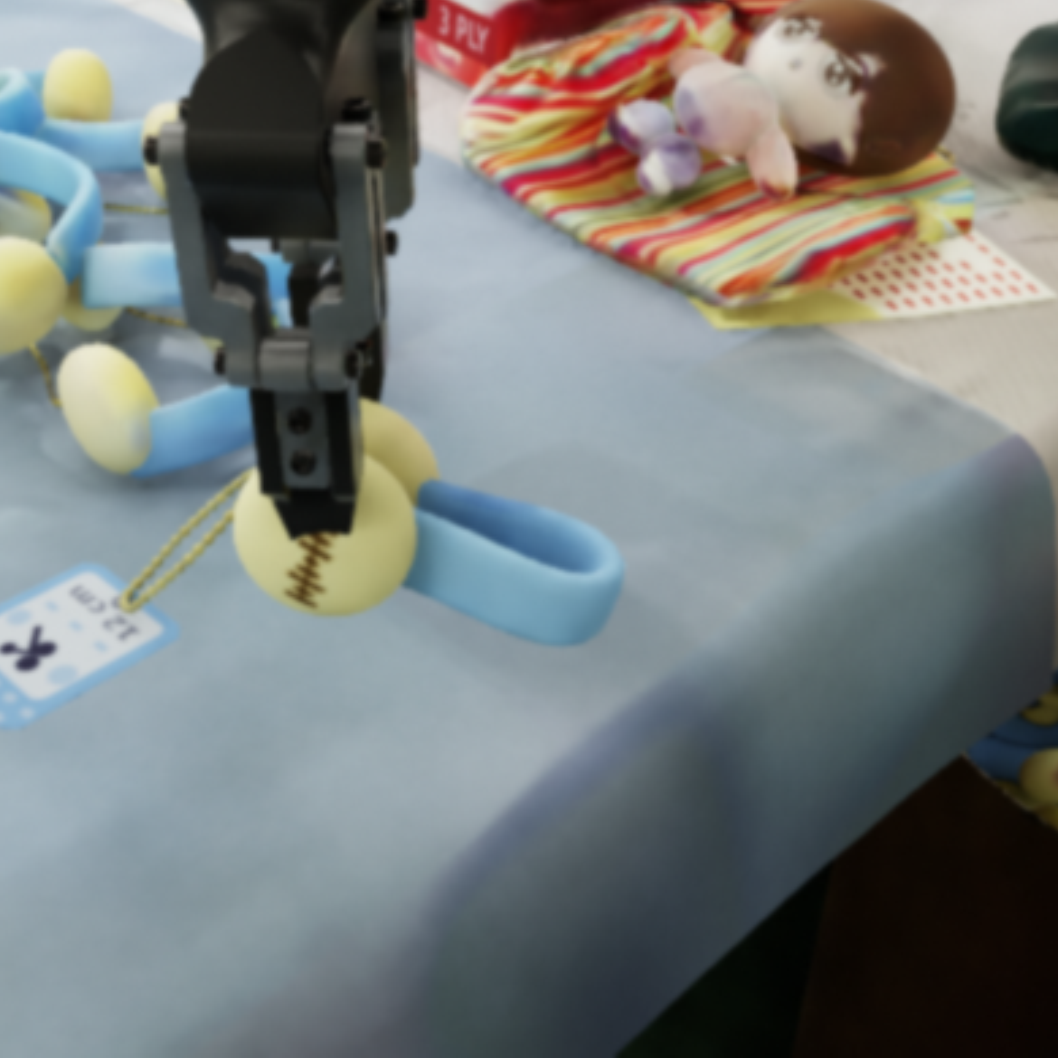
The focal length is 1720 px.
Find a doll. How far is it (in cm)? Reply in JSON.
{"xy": [804, 74], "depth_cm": 75.6}
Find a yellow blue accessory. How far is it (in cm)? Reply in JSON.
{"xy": [1, 307], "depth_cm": 56.7}
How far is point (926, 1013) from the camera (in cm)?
98.9
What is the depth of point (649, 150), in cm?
75.3
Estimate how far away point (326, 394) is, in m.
0.34
